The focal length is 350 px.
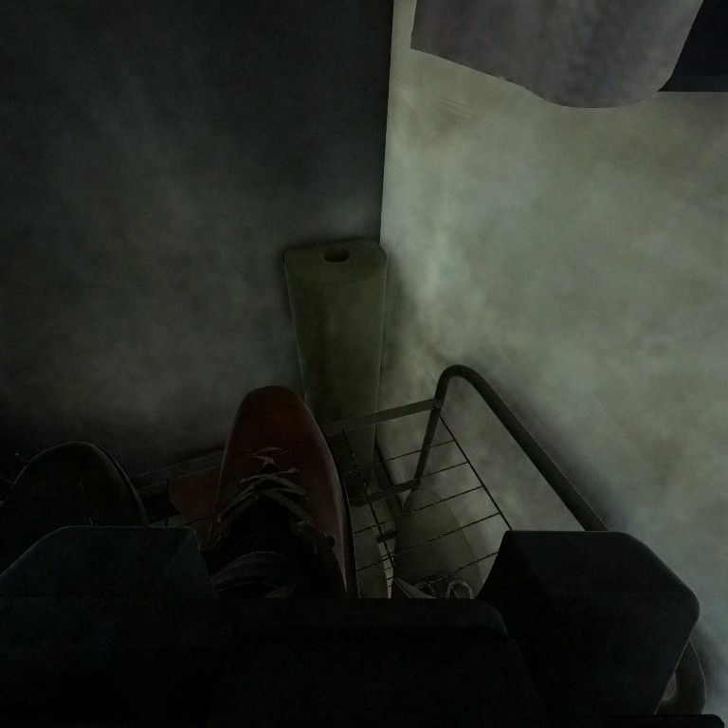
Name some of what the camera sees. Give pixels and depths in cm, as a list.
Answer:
- rolled mat (350, 373): 54.6 cm
- shoe rack (559, 484): 25.2 cm

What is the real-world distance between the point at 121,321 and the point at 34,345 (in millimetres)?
105

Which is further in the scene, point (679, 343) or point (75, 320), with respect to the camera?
point (75, 320)

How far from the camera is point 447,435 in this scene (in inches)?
17.97

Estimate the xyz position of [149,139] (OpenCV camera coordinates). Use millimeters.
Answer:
(-218, -228, 358)

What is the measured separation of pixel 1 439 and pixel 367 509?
2.220ft

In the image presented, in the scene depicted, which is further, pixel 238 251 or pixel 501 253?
pixel 238 251

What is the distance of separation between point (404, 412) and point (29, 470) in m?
0.331

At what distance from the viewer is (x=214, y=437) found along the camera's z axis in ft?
2.279

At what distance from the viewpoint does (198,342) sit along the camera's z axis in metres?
0.538

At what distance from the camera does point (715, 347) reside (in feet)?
0.537

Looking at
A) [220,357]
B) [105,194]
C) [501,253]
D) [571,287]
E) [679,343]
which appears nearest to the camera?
[679,343]

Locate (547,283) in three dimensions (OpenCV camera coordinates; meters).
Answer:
(0.130, -0.057, 0.249)

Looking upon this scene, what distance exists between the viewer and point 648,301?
0.613ft

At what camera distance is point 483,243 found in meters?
0.305

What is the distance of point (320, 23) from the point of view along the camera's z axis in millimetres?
347

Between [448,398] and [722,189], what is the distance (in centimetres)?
30.9

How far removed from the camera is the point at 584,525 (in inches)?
9.29
